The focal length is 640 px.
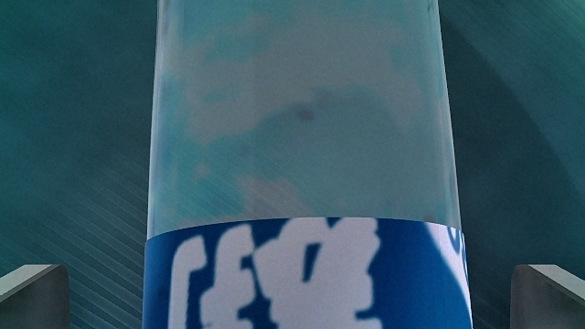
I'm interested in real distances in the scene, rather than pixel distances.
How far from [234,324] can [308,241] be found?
0.64 inches

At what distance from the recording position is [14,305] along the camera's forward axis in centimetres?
9.9

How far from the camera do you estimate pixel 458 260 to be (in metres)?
0.108

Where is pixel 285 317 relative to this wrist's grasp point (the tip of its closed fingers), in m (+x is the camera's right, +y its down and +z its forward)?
(-0.001, -0.007, -0.038)

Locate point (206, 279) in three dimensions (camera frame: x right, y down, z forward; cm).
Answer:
(-1.3, 1.7, 9.7)

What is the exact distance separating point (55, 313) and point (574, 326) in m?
0.088

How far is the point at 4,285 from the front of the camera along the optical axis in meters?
0.104

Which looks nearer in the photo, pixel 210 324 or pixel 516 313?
pixel 210 324

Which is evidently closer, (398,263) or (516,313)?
(398,263)

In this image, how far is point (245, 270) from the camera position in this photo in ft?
0.310

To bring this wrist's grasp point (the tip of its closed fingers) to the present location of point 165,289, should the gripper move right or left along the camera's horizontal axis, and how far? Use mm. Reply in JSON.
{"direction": "left", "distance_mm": 20}

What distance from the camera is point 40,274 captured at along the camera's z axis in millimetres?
111

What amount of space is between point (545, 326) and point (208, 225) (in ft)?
0.192

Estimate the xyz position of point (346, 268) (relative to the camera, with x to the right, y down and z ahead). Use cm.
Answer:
(0.8, 1.5, 9.4)

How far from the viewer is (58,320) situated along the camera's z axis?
11.7 cm

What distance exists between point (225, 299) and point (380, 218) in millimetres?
26

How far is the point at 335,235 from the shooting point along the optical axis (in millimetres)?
95

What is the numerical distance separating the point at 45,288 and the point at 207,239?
0.112 feet

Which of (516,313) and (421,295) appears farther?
(516,313)

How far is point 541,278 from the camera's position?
10.8 centimetres

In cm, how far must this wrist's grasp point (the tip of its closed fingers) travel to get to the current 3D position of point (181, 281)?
3.5

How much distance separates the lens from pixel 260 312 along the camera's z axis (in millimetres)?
92

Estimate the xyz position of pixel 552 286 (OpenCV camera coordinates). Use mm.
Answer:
(42, 20, 104)
